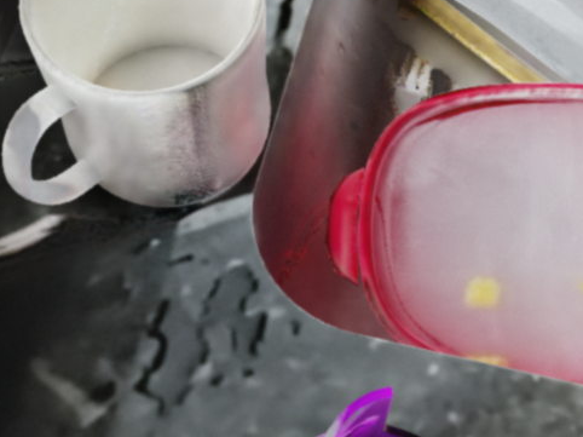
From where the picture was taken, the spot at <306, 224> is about 0.601 meters away.
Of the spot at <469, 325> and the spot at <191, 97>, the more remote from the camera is the spot at <469, 325>.
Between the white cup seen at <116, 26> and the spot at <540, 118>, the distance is 0.204 meters.
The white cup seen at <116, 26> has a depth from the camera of 0.486 meters.
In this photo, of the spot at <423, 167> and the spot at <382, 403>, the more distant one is the spot at <423, 167>.
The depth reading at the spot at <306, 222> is 0.601 meters.
